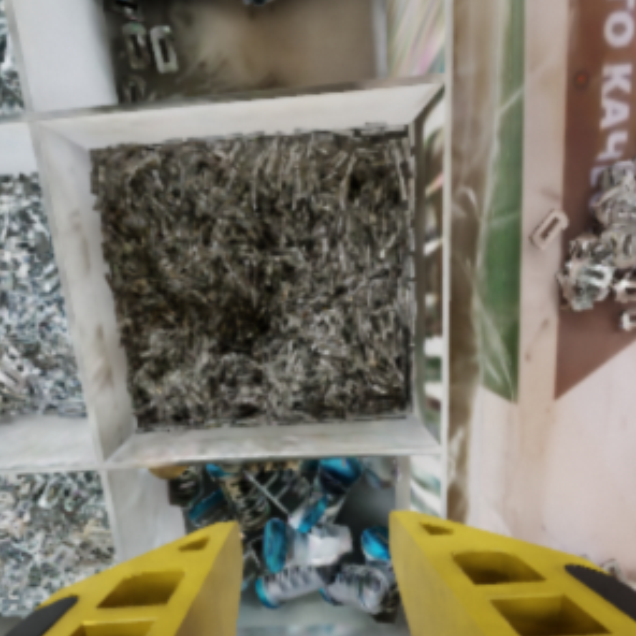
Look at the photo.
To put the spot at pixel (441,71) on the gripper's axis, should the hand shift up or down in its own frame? up
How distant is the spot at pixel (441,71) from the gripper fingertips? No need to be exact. about 0.11 meters
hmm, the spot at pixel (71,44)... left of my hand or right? left
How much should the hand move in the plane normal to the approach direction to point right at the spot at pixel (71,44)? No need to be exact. 0.06 meters left, then 0.12 meters up
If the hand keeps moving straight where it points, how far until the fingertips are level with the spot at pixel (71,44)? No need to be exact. about 0.04 meters
